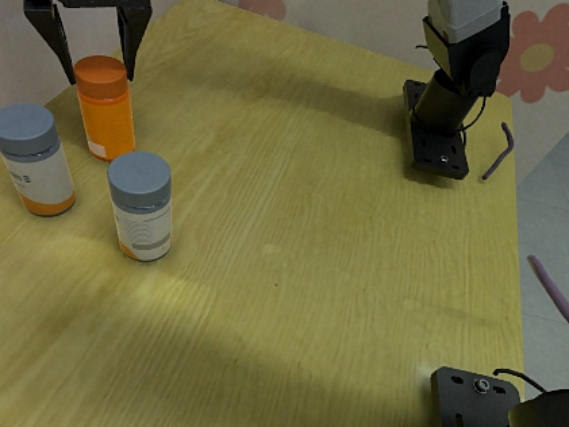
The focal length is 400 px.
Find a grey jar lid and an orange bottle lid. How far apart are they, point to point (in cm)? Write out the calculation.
Grey jar lid: at (138, 177), depth ≈ 32.0 cm
Orange bottle lid: at (112, 73), depth ≈ 39.2 cm
Gap in the image plane ≈ 12.4 cm
Depth gap = 39.2 − 32.0 = 7.2 cm
Total distance = √(gap in the image plane² + depth gap²) = √(12.4² + 7.2²) = 14.3 cm
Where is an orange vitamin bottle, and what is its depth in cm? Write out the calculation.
Location: (111, 126)
Edge pixels: (84, 126), (132, 121)
Span in the image = √((132 − 84)² + (126 − 121)²) = 48 px
Real span ≈ 5.1 cm
Depth = focal length × real span / span in the image = 400 × 5.1 / 48 = 42.5 cm
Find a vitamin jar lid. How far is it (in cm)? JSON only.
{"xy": [31, 131], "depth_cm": 33.2}
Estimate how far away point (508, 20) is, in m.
0.410
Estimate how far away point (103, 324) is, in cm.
34.7
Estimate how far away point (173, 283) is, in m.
0.380
